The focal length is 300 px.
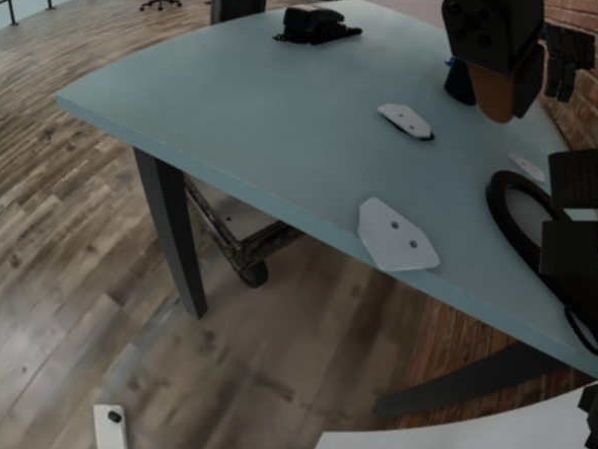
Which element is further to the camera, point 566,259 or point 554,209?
point 554,209

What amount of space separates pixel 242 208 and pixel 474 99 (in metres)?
0.513

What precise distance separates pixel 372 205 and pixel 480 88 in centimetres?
14.9

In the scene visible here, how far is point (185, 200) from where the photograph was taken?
1.652 ft

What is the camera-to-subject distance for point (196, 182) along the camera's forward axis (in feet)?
2.202

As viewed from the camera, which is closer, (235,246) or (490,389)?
(490,389)

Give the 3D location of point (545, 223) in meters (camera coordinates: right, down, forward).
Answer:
(0.107, 0.000, 0.100)

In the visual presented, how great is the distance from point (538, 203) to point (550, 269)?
0.914 ft

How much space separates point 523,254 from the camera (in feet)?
0.744

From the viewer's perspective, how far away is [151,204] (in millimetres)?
475

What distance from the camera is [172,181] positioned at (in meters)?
0.440

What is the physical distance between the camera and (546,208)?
0.934ft

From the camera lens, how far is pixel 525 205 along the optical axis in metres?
0.280

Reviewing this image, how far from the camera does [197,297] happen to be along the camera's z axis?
765 mm

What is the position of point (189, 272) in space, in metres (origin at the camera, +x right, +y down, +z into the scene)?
(-0.251, 0.111, 0.652)

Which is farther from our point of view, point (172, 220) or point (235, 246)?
point (235, 246)

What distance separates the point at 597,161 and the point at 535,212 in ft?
0.828
